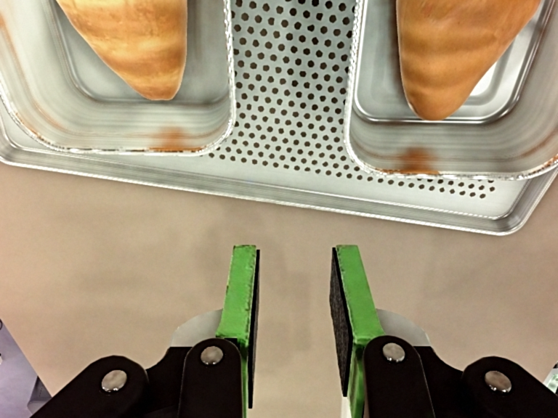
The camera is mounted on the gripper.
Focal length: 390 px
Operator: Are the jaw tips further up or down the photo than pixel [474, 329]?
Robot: up
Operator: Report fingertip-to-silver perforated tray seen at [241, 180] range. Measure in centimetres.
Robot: 19
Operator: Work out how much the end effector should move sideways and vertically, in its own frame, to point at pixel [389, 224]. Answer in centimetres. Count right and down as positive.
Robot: +9, +9
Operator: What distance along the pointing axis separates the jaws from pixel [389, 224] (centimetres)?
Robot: 18
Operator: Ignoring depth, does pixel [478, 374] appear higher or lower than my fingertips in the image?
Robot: lower
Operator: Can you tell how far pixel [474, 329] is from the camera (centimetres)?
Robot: 40
